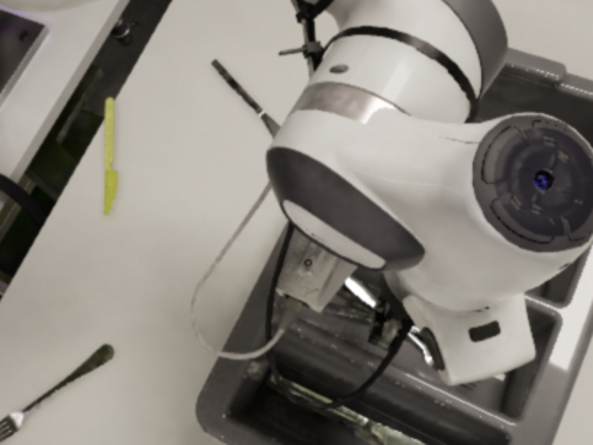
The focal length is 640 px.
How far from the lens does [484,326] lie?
17.32 inches

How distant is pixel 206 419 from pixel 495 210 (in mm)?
437

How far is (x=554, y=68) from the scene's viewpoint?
2.416 feet

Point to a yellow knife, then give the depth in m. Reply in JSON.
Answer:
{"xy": [110, 193], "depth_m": 0.851}

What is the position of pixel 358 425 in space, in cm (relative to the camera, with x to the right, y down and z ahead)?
(6.8, 22.4, 71.1)

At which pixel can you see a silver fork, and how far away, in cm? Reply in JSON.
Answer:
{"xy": [108, 354], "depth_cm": 77.8}

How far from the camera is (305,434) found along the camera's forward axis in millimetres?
713

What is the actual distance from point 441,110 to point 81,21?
742 mm

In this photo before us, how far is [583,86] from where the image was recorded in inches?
29.05

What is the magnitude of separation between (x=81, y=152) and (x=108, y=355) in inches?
31.30

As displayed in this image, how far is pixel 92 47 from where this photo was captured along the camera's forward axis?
92.9cm

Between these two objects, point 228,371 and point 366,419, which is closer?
point 228,371

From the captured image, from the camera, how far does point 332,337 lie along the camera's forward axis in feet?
2.183

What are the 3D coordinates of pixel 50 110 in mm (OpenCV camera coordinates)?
(-356, -162, 890)

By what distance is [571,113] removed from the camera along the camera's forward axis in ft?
2.514

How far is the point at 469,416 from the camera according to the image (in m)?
0.637

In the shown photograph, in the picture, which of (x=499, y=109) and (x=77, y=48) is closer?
(x=499, y=109)

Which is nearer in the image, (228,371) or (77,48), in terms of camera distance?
(228,371)
